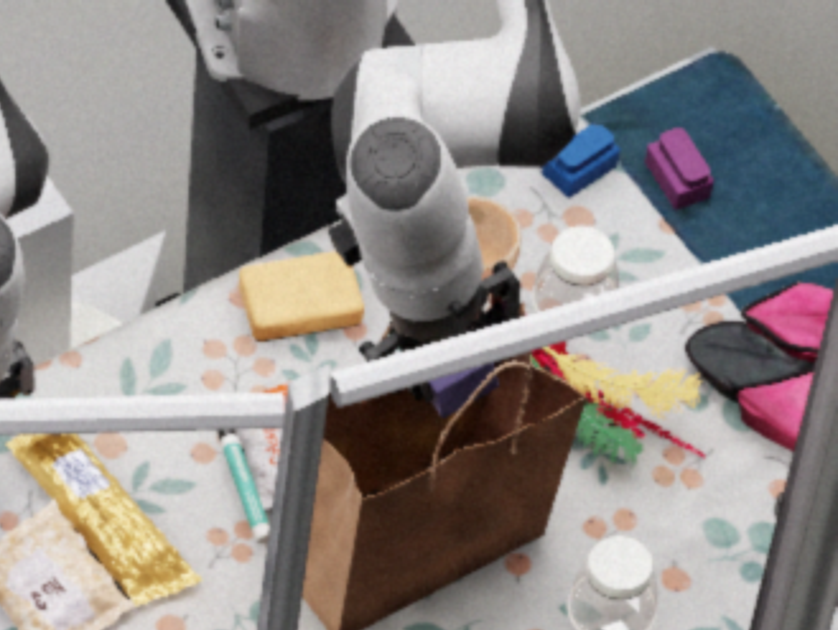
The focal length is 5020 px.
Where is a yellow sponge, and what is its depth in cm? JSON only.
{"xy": [289, 304], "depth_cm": 434.4}
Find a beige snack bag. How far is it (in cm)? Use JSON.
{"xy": [42, 572], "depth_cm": 419.1}
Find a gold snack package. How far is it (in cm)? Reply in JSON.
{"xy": [115, 513], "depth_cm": 423.1}
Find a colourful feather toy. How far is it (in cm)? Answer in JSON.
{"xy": [584, 378], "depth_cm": 428.9}
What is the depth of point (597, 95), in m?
5.42
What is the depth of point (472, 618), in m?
4.20
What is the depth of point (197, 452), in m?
4.29
